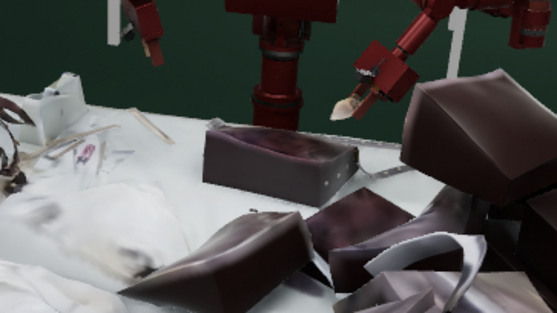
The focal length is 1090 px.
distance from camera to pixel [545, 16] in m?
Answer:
approximately 2.40 m
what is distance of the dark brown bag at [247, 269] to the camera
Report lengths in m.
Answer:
approximately 1.88 m
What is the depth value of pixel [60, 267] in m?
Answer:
approximately 1.94 m
